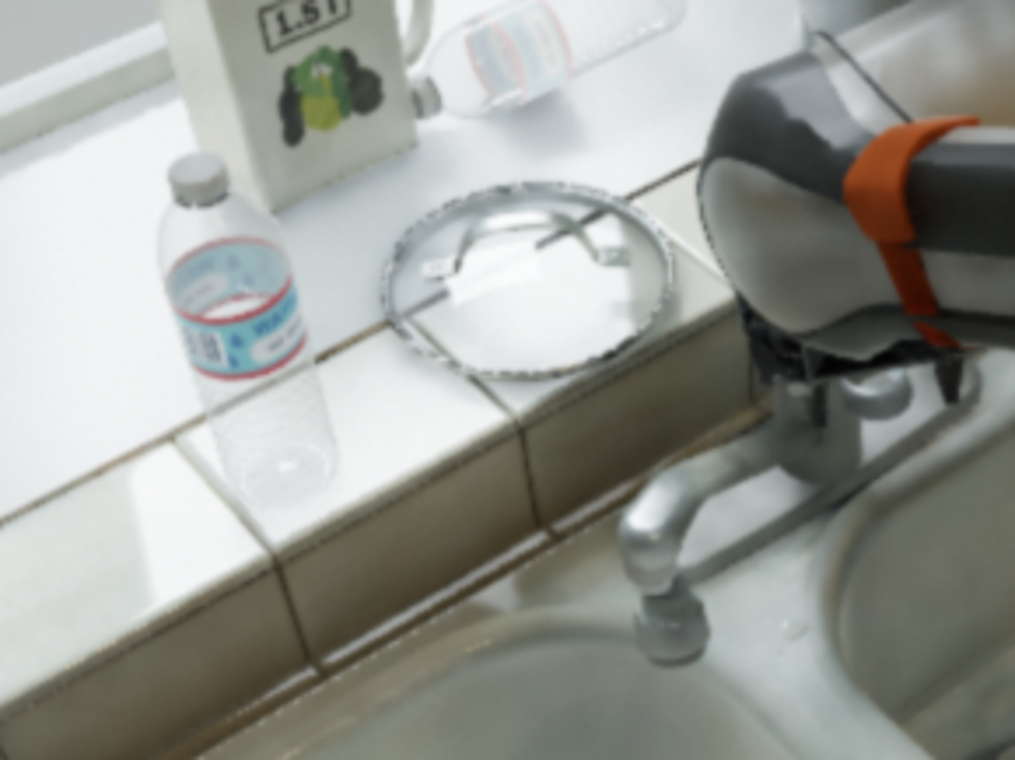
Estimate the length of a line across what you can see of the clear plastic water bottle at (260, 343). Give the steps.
True size ~ 5.9 cm
Edge pixels: (189, 362), (307, 331)
Size in the image = sqrt((307 - 189)**2 + (362 - 331)**2) = 122 px
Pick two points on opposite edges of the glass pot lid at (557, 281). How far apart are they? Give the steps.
True size ~ 16.9 cm
Edge pixels: (381, 281), (674, 281)
Size in the image = 674 - 381 = 293 px
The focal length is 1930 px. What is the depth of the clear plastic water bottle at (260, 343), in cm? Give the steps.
Distance = focal length * true size / size in the image = 1930 * 5.9 / 122 = 93.3 cm
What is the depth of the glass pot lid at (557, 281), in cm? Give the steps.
Distance = focal length * true size / size in the image = 1930 * 16.9 / 293 = 111.3 cm
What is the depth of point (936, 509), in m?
1.14
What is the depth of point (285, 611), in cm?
101.7
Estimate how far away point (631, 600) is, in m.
1.07
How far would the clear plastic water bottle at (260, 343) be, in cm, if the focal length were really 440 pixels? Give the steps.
Distance = focal length * true size / size in the image = 440 * 5.9 / 122 = 21.3 cm
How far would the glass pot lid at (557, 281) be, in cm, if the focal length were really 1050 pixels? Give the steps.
Distance = focal length * true size / size in the image = 1050 * 16.9 / 293 = 60.6 cm
